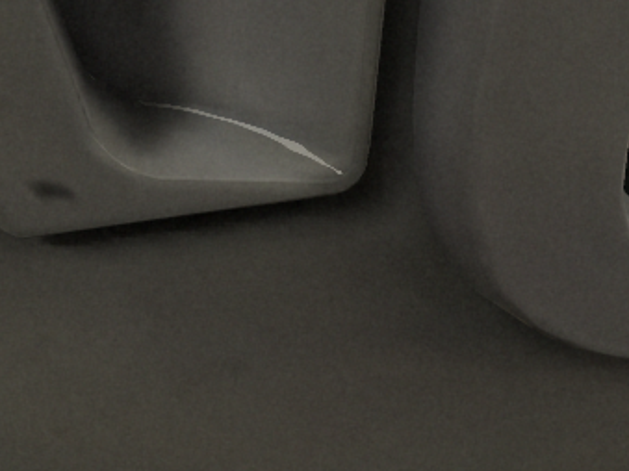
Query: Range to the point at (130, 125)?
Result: 78 mm
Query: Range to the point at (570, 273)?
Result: 90 mm
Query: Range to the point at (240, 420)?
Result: 121 mm
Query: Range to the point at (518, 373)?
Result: 126 mm
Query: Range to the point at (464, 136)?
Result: 72 mm
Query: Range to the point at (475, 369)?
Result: 123 mm
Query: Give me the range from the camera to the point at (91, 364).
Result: 98 mm
